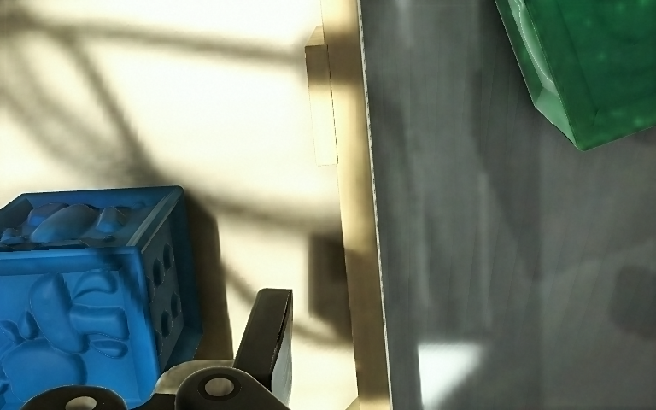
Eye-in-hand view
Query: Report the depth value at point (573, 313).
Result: 26.1 cm
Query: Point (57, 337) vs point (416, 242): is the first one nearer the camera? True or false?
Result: true
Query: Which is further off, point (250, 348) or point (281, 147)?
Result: point (281, 147)
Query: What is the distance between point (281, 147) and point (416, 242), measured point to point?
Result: 5.5 cm
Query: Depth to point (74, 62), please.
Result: 23.7 cm
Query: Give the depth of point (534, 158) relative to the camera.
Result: 24.5 cm
